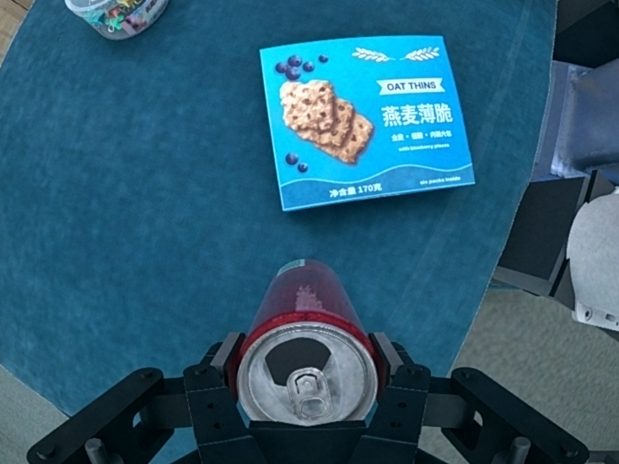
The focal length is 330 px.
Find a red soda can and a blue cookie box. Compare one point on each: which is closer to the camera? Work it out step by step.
Red soda can: at (324, 371), depth ≈ 12.0 cm
Blue cookie box: at (388, 117), depth ≈ 24.3 cm
Compare the depths: 12.0 < 24.3
Closer to the camera: red soda can
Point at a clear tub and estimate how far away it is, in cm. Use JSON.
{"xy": [137, 17], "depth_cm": 24.1}
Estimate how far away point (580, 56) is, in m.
0.451
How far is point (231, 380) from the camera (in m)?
0.116
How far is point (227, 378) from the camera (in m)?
0.111
